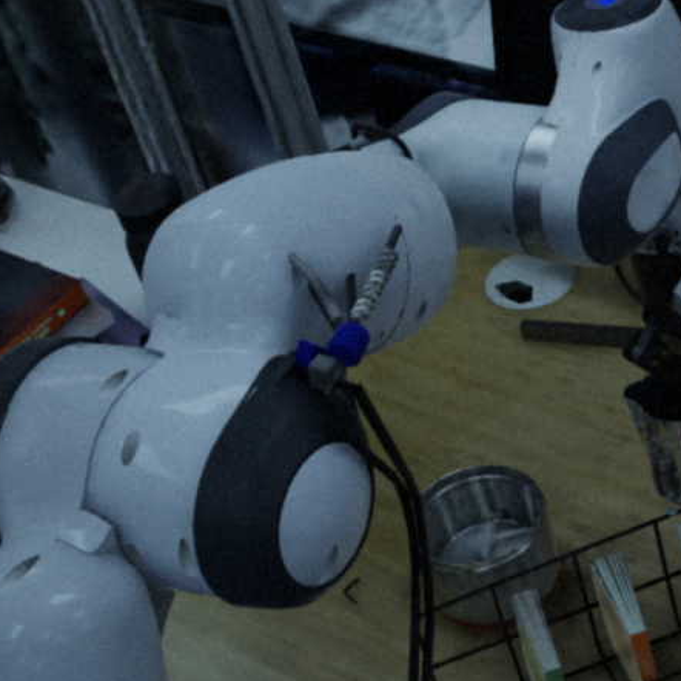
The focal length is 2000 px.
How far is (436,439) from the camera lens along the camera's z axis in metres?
1.834

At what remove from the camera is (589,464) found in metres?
1.755

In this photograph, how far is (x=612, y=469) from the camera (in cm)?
174.3

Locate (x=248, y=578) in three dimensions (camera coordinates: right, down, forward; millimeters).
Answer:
(-41, 107, 900)

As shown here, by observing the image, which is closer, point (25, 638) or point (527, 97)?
point (25, 638)

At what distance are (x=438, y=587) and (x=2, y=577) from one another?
0.760 meters

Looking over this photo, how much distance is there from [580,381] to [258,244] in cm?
92.6

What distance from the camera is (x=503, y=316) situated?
1.942m

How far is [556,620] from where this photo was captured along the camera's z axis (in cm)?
156.2

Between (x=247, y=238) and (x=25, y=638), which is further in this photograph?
(x=247, y=238)

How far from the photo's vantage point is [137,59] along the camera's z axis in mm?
2080

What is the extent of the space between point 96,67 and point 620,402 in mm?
1190

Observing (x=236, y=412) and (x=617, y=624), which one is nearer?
(x=236, y=412)

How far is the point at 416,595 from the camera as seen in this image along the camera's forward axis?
3.287 ft

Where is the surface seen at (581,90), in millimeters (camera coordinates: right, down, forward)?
(147, -153, 1221)

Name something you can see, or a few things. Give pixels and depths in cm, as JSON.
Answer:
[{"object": "silver container", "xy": [670, 412], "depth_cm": 150.1}]

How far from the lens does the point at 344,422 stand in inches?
35.77

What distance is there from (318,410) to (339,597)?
823mm
